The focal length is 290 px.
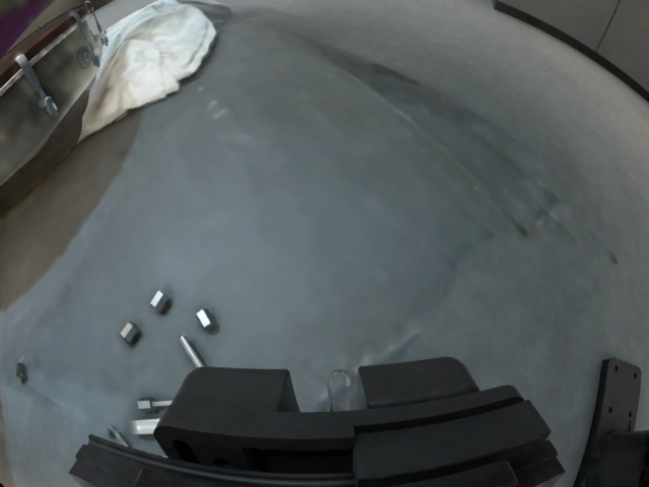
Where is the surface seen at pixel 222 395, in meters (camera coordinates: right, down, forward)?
(-0.017, 0.025, 0.042)

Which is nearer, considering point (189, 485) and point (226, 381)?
point (189, 485)

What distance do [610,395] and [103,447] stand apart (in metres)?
0.332

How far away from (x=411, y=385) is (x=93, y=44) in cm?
52.2

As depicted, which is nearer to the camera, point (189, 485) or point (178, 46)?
point (189, 485)

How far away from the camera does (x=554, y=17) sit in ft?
1.717

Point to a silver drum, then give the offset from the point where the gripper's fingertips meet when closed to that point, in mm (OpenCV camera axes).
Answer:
[44,79], offset (-323, -279, 44)

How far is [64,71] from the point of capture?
0.210 metres

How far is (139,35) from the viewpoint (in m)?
0.340

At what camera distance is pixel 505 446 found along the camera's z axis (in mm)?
28

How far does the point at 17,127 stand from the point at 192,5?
0.488 meters

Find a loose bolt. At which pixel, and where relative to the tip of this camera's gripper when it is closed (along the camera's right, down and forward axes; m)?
[148, 407], offset (-0.129, 0.025, 0.019)

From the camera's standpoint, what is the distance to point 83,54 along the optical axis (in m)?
0.234

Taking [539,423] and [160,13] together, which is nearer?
[539,423]

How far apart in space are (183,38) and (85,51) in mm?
185

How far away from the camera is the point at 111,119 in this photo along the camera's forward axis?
1.032ft

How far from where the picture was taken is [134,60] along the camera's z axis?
12.49 inches

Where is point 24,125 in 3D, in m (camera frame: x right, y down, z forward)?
(-0.336, -0.133, 0.185)

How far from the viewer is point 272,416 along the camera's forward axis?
0.121 feet

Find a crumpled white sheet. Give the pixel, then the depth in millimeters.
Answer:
(156,51), 330 millimeters
